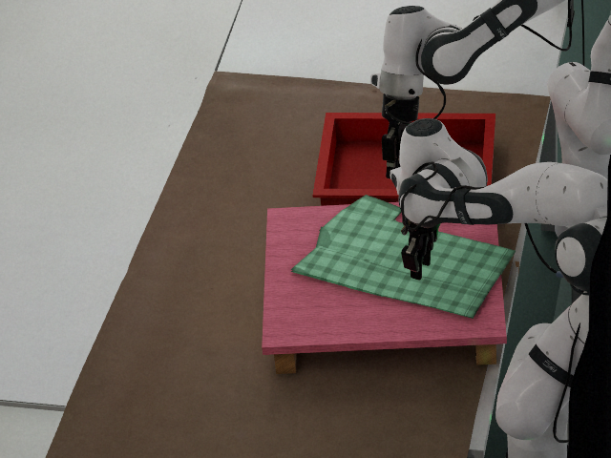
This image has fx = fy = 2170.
Looking at the pink platform at (343,319) and the surface at (297,82), the camera sits closer to the pink platform at (343,319).
Looking at the surface at (317,88) and the surface at (431,213), the camera sits closer to the surface at (431,213).
The depth of the surface at (326,395) is 4.30m.
The range from the camera to the surface at (133,360) is 4.41m.
Looking through the camera, the surface at (126,294) is about 4.56m away.
